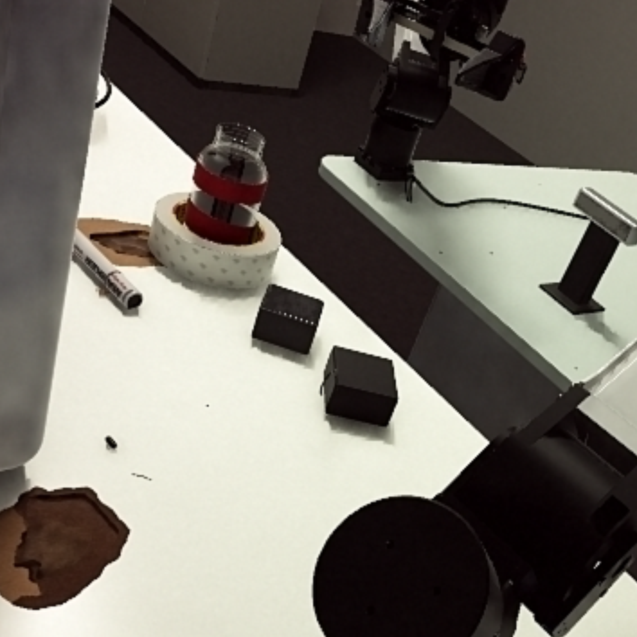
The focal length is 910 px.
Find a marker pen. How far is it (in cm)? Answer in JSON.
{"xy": [117, 287], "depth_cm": 72.4}
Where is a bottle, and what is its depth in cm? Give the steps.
Position in the image: (233, 153)
Edges: (216, 242), (242, 124)
Size in pixels = sqrt((242 - 216)^2 + (242 - 124)^2) = 121 px
True size ≈ 10.5 cm
Distance from the camera = focal length * true size / size in pixels = 910 * 10.5 / 121 = 79.0 cm
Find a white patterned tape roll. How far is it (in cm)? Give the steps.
Position in the image: (170, 236)
Edges: (151, 223), (274, 261)
Size in pixels = sqrt((274 - 151)^2 + (261 - 223)^2) = 129 px
True size ≈ 11.1 cm
Distance from the camera = focal length * true size / size in pixels = 910 * 11.1 / 129 = 78.3 cm
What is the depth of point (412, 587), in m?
0.307
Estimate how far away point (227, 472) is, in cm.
61.8
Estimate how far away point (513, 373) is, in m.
1.142
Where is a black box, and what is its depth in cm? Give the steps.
Position in the image: (283, 326)
Edges: (259, 309), (316, 328)
Size in pixels = sqrt((316 - 259)^2 + (328 - 309)^2) = 60 px
True size ≈ 4.9 cm
Distance from the camera = focal length * true size / size in pixels = 910 * 4.9 / 60 = 74.3 cm
